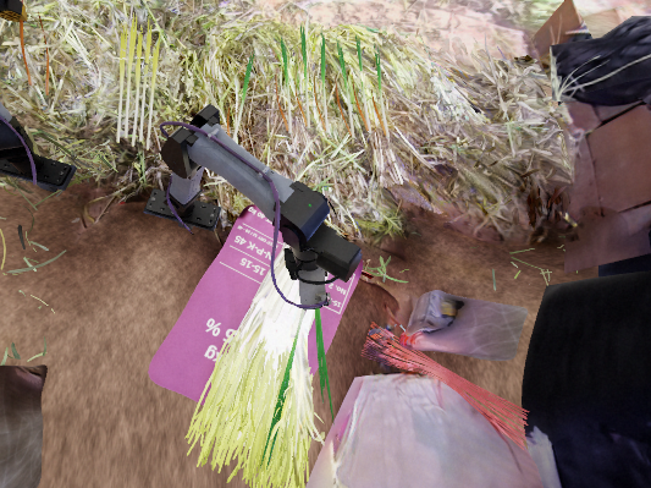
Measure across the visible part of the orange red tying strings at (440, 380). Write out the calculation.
Real size ~ 54.5 cm
Edge pixels: (366, 338), (525, 429)
Size in pixels = sqrt((525 - 366)**2 + (429 - 338)**2) = 183 px
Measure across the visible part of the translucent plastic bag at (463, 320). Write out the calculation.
Real size ~ 17.7 cm
Edge pixels: (457, 354), (468, 298)
Size in pixels = sqrt((468 - 457)**2 + (354 - 298)**2) = 57 px
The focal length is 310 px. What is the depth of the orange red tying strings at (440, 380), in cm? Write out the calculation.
Depth = focal length * real size / size in pixels = 310 * 54.5 / 183 = 92.3 cm
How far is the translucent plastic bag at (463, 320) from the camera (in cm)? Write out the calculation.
Depth = focal length * real size / size in pixels = 310 * 17.7 / 57 = 96.3 cm
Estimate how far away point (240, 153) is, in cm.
48.9
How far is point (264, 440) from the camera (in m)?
0.664
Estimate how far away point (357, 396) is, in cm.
91.7
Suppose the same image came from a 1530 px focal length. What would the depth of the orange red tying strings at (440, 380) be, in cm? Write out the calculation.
Depth = focal length * real size / size in pixels = 1530 * 54.5 / 183 = 455.7 cm
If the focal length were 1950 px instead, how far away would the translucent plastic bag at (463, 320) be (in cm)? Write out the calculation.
Depth = focal length * real size / size in pixels = 1950 * 17.7 / 57 = 605.5 cm
